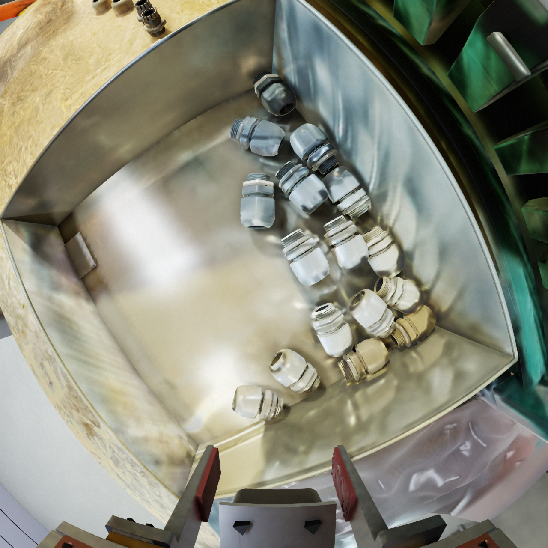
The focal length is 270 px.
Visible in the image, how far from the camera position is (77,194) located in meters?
0.216

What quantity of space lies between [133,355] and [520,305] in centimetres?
34.8

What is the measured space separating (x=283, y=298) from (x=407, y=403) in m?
0.142

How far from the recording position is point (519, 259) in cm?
13.3

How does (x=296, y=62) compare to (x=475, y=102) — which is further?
(x=296, y=62)

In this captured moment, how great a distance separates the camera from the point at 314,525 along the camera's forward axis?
0.135 ft

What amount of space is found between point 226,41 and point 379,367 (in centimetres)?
30.7

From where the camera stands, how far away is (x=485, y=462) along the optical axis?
0.254 metres

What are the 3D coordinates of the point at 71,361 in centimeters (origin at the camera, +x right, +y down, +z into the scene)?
(-16.6, 7.1, 17.0)

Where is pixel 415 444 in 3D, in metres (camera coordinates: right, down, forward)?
(0.176, 0.213, 0.257)

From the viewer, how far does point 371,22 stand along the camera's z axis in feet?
0.389

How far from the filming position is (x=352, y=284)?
251 millimetres

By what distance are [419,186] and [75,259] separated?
0.319m

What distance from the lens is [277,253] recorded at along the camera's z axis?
24.6 centimetres

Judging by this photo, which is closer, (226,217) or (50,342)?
(50,342)

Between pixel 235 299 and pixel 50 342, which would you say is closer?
pixel 50 342

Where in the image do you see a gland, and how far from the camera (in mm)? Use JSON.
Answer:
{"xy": [305, 376], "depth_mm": 225}

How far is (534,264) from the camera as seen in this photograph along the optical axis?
0.132 meters
